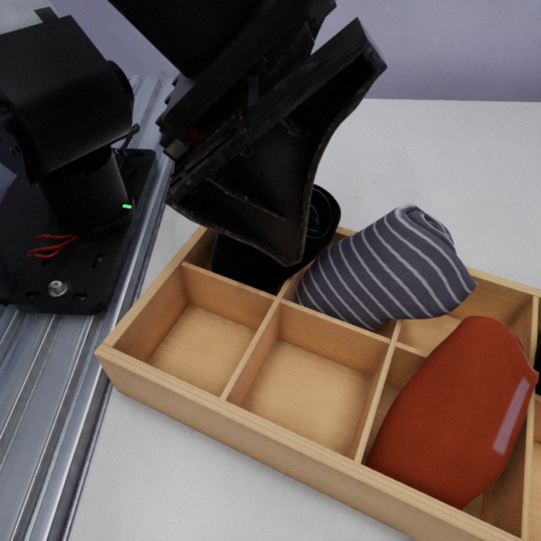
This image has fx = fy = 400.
Along the camera's viewing axis, the rust-red rolled cloth seen at <458, 400> is 19.7cm out.
The striped rolled cloth seen at <410, 255> sits 22.3cm from the camera.
From the camera's viewpoint, the farther of the spot at <317, 211> and the spot at <385, 143> is the spot at <385, 143>.
Of the spot at <29, 446> and the spot at <139, 253>, the one sitting further away is the spot at <139, 253>.
The depth of the spot at <241, 119> is 14.9cm.
As far as I can tell, the spot at <147, 3> is 14.6cm from the camera.
